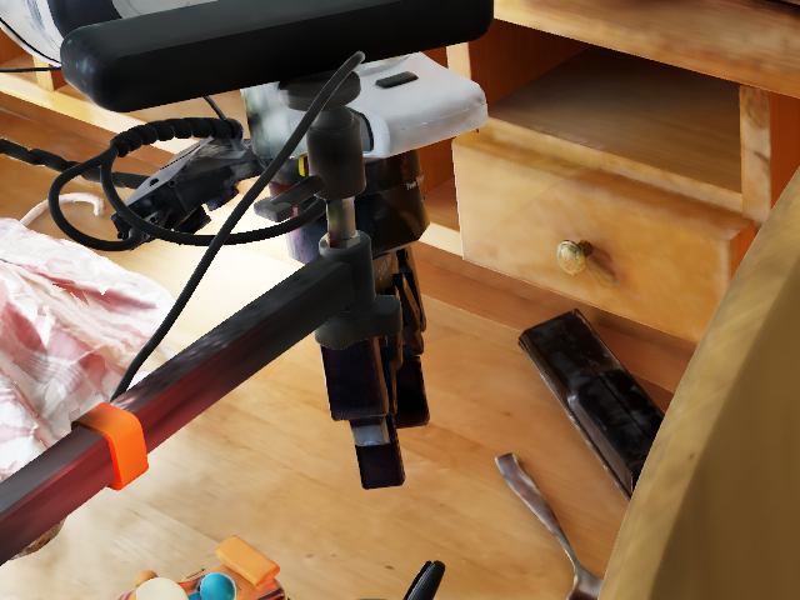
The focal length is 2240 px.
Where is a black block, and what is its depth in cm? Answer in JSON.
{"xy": [598, 373], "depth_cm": 146.7}
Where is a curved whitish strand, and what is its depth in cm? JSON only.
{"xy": [93, 199], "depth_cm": 181.2}
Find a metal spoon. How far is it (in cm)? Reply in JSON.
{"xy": [591, 586], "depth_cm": 132.3}
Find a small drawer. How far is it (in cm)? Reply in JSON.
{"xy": [564, 239], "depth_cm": 129.3}
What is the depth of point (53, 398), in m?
1.505
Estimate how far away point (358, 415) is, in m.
1.069
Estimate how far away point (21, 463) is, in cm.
143.6
